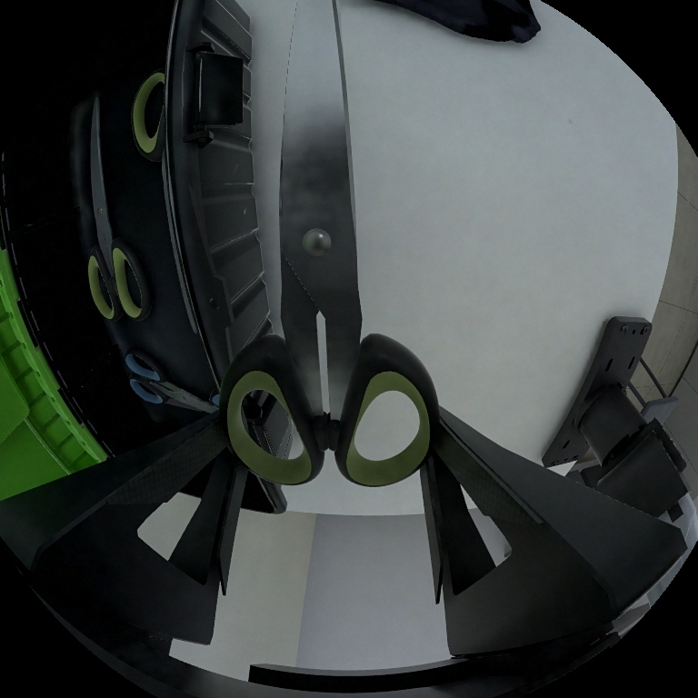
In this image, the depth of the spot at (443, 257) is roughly 6.2 inches.
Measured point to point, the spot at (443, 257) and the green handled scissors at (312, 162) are 5.3 inches apart.
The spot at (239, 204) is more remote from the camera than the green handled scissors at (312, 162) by 3.1 inches.
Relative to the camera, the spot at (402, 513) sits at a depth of 13.6 inches.
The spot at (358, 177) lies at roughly 5.3 inches from the camera.
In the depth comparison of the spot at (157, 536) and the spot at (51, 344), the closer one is the spot at (51, 344).
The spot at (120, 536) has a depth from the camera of 1.1 inches.
